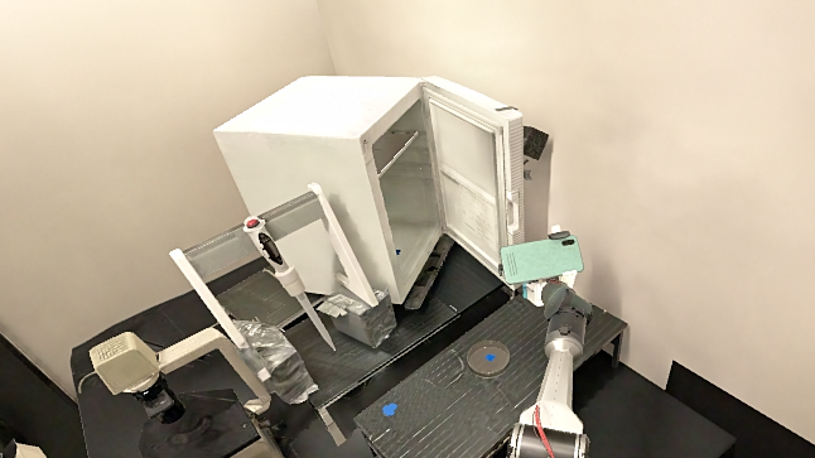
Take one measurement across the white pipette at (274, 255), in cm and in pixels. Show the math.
Actual span ≈ 17.2 cm
Edges: (248, 217), (301, 293)
Span in the image = √((301 - 248)² + (293 - 217)²) = 93 px
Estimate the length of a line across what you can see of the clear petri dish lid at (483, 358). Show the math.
Actual span ≈ 9.4 cm
Edges: (467, 358), (510, 358)
Span in the image = 510 - 467 = 43 px
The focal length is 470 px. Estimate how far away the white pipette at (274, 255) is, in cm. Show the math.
Distance from the camera = focal length · actual span / span in the image = 470 · 17.2 / 93 = 86.9 cm
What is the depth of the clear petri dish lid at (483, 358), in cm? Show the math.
Distance from the camera = focal length · actual span / span in the image = 470 · 9.4 / 43 = 102.7 cm
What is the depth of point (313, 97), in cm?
106.6
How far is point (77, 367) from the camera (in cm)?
136.7
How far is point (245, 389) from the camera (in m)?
1.243
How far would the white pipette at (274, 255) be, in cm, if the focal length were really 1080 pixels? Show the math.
Distance from the camera = focal length · actual span / span in the image = 1080 · 17.2 / 93 = 199.7 cm
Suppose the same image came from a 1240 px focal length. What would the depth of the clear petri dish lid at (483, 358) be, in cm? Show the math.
Distance from the camera = focal length · actual span / span in the image = 1240 · 9.4 / 43 = 271.1 cm
